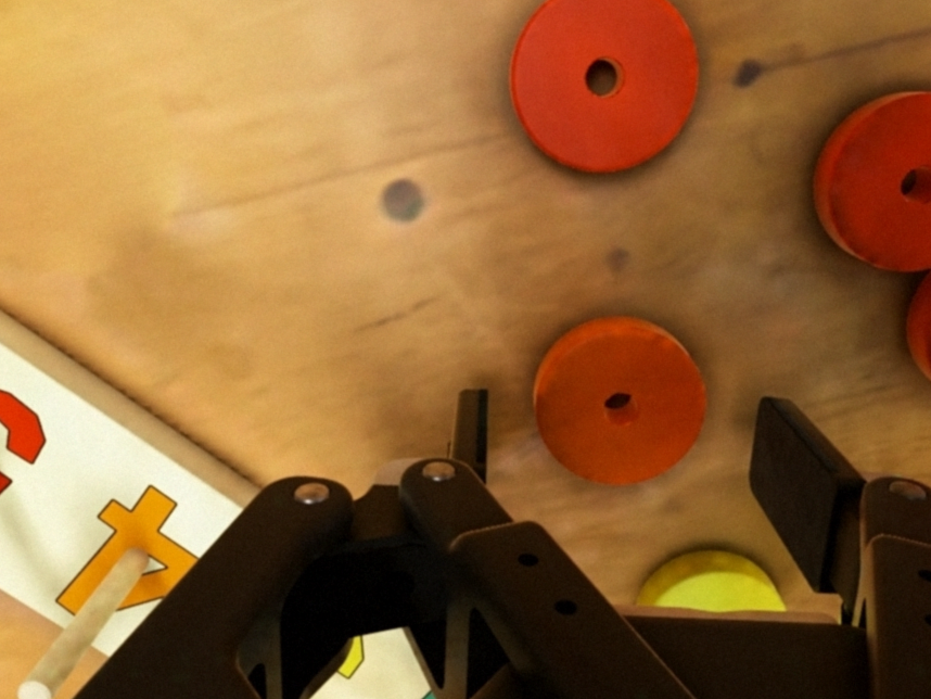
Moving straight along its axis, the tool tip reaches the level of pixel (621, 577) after 1.2cm.
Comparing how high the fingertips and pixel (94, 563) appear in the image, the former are higher.
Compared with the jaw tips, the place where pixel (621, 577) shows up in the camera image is lower.
